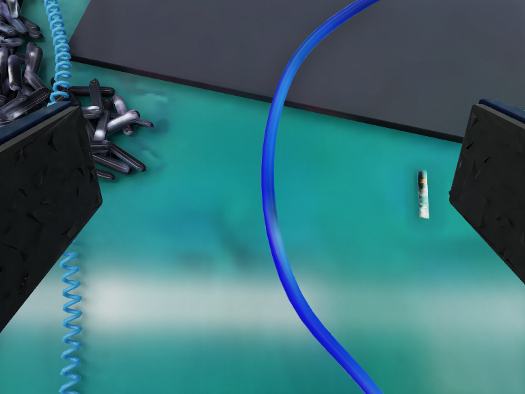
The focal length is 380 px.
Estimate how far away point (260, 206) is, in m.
0.197
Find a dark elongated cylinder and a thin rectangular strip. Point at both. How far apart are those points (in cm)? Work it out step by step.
Dark elongated cylinder: at (12, 68), depth ≈ 21.9 cm
Thin rectangular strip: at (420, 185), depth ≈ 19.4 cm
Difference in the image plane ≈ 23.5 cm
Depth difference = 21.9 - 19.4 = 2.5 cm
Straight-line distance = √(difference in the image plane² + depth difference²) = √(23.5² + 2.5²) = 23.6 cm
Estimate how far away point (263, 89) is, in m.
0.213
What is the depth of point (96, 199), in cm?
9.3
